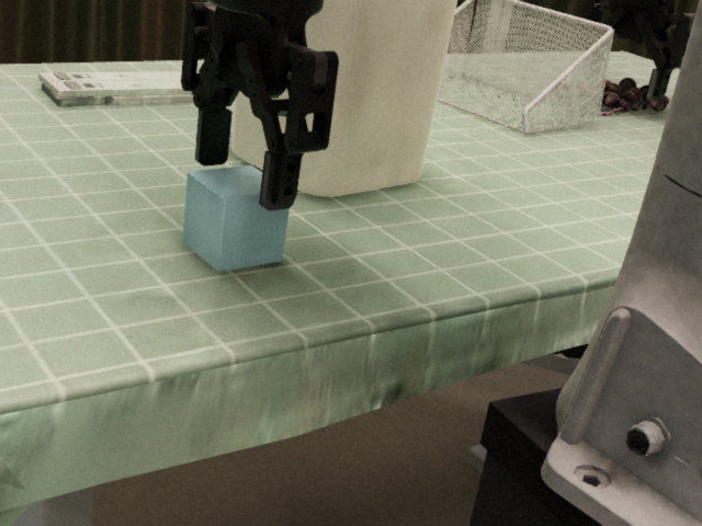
Input: Need depth of the spot at pixel (626, 156) from the camera. Report lengths in inches. Digits only.
Output: 40.5
Input: how much deeper in the frame is the white wire mesh basket @ (574, 65) than the light blue cube @ (225, 224)
Report lengths in inches. Digits only.
Output: 16.9
Input: Report the point-to-point distance between the white wire mesh basket @ (574, 65) and the light blue cube @ (225, 224). Report lengths in inches. Digits only.
Output: 22.3
